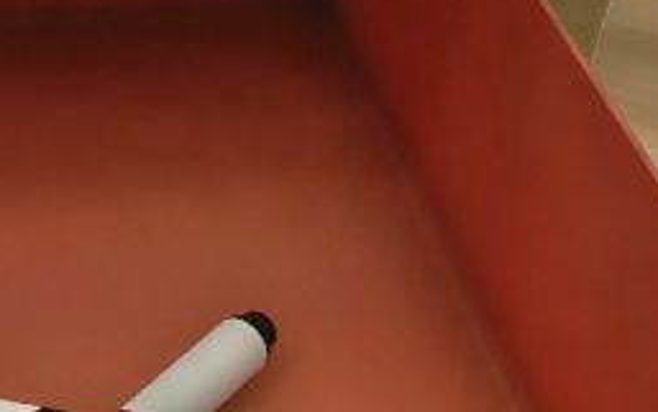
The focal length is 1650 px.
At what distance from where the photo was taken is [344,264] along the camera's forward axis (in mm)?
285

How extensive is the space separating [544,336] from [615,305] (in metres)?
0.025

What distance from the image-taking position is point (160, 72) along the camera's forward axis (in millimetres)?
320

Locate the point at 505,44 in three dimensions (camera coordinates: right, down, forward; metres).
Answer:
(0.028, -0.025, 0.262)

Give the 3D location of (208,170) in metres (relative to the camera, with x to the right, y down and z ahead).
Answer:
(-0.022, -0.006, 0.299)

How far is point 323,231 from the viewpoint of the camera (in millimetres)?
291

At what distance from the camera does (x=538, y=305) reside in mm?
257

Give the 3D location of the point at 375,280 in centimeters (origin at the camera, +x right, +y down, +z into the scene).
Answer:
(0.8, 1.3, 28.3)

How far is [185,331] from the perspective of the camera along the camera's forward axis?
26.7cm

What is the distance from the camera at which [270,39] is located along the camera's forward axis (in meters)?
0.333

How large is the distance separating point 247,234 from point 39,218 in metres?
0.036

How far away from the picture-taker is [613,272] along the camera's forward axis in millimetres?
233

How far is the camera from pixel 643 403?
227mm

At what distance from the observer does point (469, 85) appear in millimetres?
277
